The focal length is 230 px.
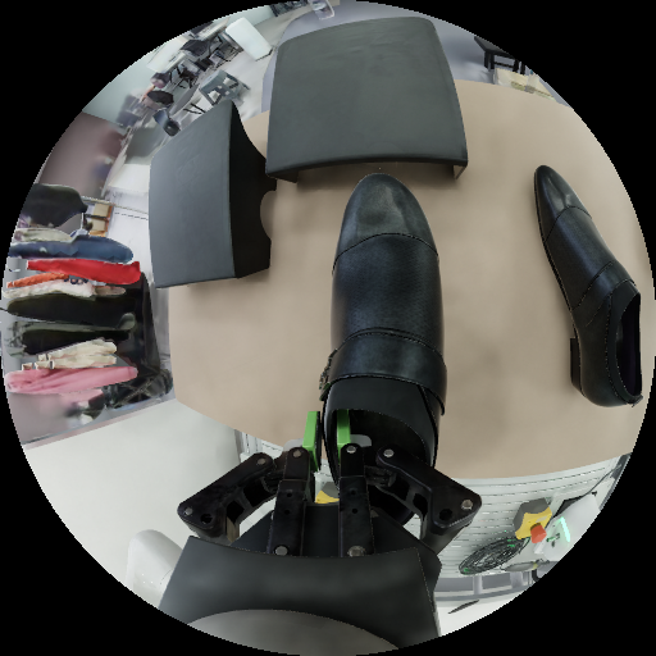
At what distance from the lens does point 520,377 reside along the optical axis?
7.36 inches

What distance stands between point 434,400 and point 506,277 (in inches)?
7.38

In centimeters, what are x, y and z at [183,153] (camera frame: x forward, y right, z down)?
(20.6, -20.4, -24.8)

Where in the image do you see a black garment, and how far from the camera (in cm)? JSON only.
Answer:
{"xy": [78, 311], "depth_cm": 53.8}

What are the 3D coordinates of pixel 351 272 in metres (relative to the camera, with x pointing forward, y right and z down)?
(0.149, 0.016, -0.037)

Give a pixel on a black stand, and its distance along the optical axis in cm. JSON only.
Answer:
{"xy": [349, 76], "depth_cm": 13.5}

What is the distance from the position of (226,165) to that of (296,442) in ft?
0.911

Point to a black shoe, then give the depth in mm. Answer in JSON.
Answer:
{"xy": [563, 246], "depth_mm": 127}

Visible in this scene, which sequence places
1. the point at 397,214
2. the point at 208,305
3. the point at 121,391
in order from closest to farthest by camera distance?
the point at 397,214
the point at 208,305
the point at 121,391

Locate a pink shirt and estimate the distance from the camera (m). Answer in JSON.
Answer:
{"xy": [87, 379], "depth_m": 0.574}

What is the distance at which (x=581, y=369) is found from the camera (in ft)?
0.435

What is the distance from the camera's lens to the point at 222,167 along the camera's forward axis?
19.4 cm

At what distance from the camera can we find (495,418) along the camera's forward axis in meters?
0.200

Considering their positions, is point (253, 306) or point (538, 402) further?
point (253, 306)

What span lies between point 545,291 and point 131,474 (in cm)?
167.3

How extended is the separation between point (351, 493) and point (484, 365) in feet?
0.686

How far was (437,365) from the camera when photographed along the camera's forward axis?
10.6 centimetres

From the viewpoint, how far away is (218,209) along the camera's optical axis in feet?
0.699

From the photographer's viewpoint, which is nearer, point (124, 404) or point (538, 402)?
point (538, 402)

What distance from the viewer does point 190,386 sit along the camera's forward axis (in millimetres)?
386

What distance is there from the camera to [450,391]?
0.723 ft
